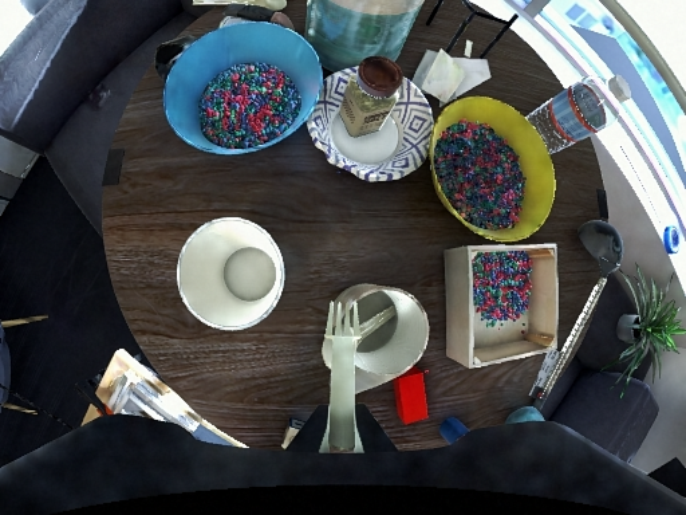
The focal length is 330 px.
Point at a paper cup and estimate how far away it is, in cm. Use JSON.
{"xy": [245, 258], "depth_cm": 34.8}
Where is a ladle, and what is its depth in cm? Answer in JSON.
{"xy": [604, 247], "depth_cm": 35.2}
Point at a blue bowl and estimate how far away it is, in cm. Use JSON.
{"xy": [249, 110], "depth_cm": 34.7}
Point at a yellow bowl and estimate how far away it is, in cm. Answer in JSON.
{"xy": [476, 142], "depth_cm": 37.6}
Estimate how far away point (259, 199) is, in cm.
36.2
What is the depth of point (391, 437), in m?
0.367
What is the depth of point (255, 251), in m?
0.350
